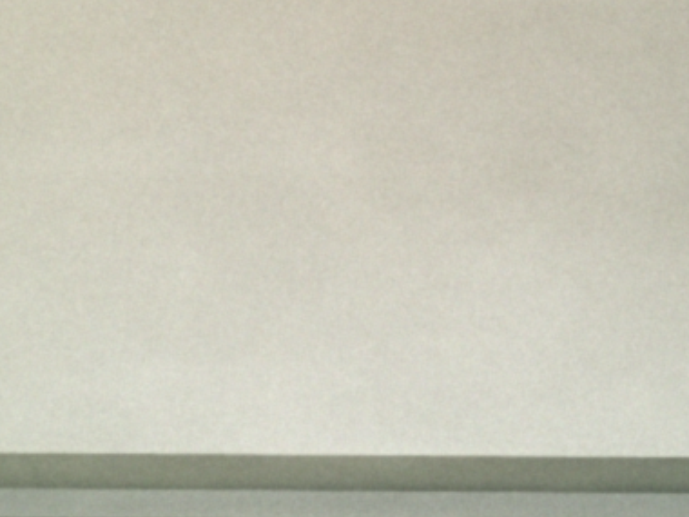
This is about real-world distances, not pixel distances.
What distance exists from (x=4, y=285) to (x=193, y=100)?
0.016 meters

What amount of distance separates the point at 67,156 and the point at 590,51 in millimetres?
33

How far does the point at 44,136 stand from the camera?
10.1 cm

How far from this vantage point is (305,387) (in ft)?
0.323

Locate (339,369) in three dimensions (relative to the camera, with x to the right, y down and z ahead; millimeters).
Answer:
(0, 7, 99)

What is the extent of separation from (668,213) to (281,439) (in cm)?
2.7

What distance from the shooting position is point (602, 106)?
0.101m

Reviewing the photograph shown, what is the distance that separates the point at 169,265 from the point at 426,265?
16 mm

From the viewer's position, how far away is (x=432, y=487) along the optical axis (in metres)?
0.103

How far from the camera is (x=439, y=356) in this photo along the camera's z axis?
99mm

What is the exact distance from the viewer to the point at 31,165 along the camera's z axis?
0.101 metres

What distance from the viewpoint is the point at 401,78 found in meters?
0.101

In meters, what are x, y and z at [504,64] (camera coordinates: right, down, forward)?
(0.010, -0.012, 0.101)

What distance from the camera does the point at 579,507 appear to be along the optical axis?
0.103m

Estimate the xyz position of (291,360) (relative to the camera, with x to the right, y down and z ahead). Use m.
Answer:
(-0.003, 0.006, 0.099)

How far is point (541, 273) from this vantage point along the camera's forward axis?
0.326 ft
